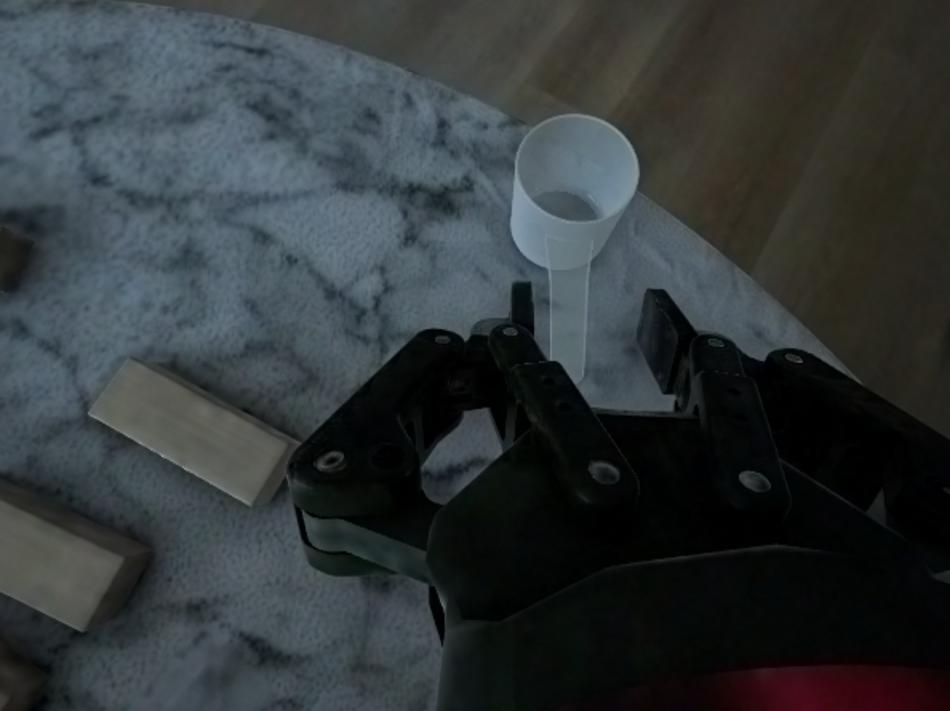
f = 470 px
1. Measure how far the small translucent cup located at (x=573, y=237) sits above or below the gripper's centerline in the wrist view. Answer in centimeters. Round it.
up by 2 cm
2. If the end effector travels 6 cm straight along where it's pointed, does it stop short of point (x=141, y=266)?
nope
3. How far to go forward till I'm level with point (x=606, y=376), in centimeters? Round it.
approx. 1 cm
4. How big is the sideways gap from the hand to point (x=400, y=251), and which way, in centimeters? Round it.
left by 8 cm
5. I'm trying to aim at point (x=606, y=376) — tell me the sideways and up/down shift. Answer in centimeters. Round it.
right by 1 cm, down by 4 cm
6. Camera distance of the small translucent cup, in centimeters? Round it.
approx. 18 cm
